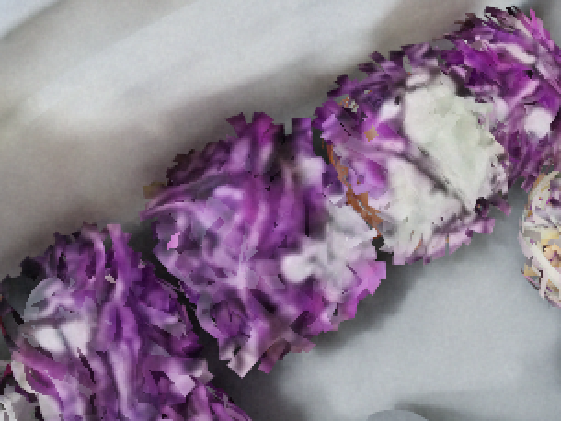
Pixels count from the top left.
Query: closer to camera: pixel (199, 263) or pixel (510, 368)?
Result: It looks like pixel (199, 263) is nearer.
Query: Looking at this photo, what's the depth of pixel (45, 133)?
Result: About 8.3 centimeters.
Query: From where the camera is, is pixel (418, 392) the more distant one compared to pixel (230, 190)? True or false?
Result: True.
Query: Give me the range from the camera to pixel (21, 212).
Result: The camera is 10.2 centimeters from pixel (21, 212).
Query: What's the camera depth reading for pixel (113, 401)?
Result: I'd estimate 10.5 centimeters.
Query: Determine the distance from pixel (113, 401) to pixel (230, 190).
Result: About 7.3 centimeters.
